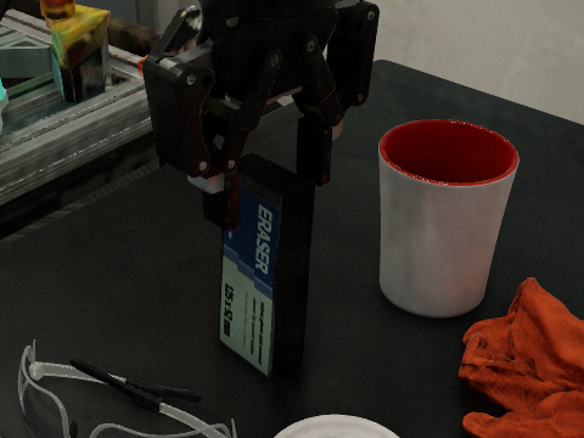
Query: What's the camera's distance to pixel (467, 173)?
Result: approx. 659mm
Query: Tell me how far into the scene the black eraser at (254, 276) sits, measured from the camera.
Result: approx. 565mm
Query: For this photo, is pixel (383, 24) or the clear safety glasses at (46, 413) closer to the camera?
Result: the clear safety glasses at (46, 413)
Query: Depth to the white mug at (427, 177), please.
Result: approx. 667mm
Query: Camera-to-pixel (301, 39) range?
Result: approx. 484mm
